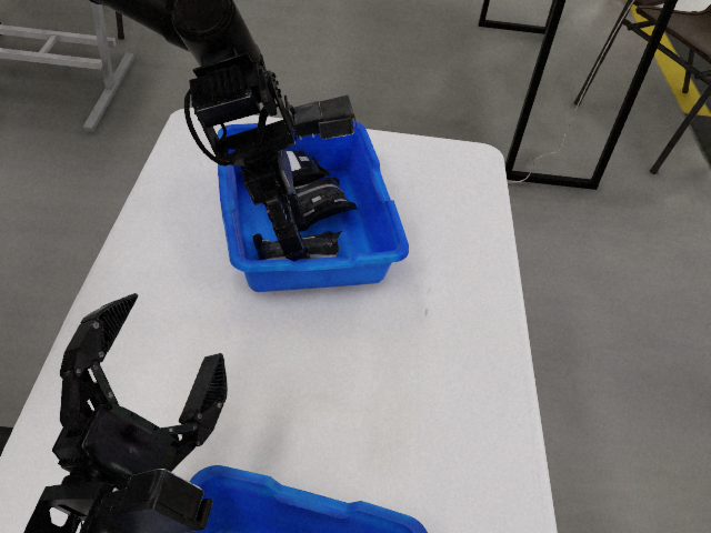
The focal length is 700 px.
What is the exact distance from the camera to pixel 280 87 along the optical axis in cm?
274.1

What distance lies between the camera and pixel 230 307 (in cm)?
93.3

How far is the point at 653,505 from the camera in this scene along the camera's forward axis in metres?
1.623

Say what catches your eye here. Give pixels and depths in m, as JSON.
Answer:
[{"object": "chair", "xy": [701, 48], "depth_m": 2.378}]

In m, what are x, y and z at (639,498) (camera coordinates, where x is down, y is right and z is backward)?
(0.540, 0.662, -1.633)

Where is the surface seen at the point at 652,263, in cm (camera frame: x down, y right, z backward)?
(-0.9, 94.2, -221.9)

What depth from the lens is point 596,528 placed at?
1570mm

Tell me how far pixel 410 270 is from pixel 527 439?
0.298m

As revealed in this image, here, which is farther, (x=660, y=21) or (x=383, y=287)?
(x=660, y=21)

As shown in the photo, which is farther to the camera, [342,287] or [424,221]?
[424,221]

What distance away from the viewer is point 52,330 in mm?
1808

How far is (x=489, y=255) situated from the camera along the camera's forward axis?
105.5cm

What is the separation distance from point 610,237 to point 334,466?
176.6 centimetres

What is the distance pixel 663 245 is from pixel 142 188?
5.896ft

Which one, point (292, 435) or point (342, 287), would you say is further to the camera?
point (342, 287)

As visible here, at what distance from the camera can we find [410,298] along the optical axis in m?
0.977

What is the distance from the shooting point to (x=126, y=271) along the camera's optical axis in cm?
96.0

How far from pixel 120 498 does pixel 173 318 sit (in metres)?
0.429
